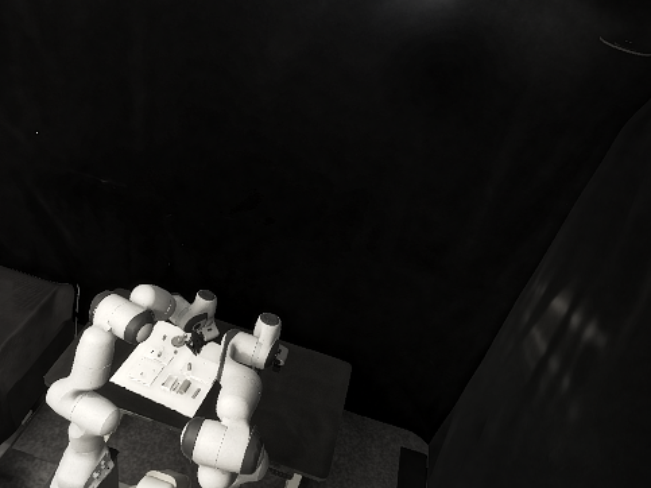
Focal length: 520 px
Prompt: Compare the spot at (307, 367) with the spot at (228, 453): which one is closer to the camera?
Response: Looks like the spot at (228, 453).

Prompt: Say the depth of the spot at (208, 355).
Response: 2.32 m or so.

Prompt: How far is the spot at (169, 378) from me, looking through this camera?
Response: 2.18 m from the camera.

Prompt: How far is the spot at (10, 281) from where the picture was taken?
Response: I'd say 2.40 m.

